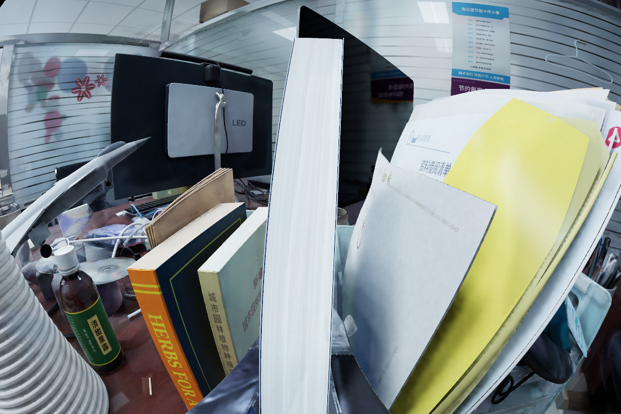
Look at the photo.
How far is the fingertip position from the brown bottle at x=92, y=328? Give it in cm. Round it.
31
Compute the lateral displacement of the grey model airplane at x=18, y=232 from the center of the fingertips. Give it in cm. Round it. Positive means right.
-41
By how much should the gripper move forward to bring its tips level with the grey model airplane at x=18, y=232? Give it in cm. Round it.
10
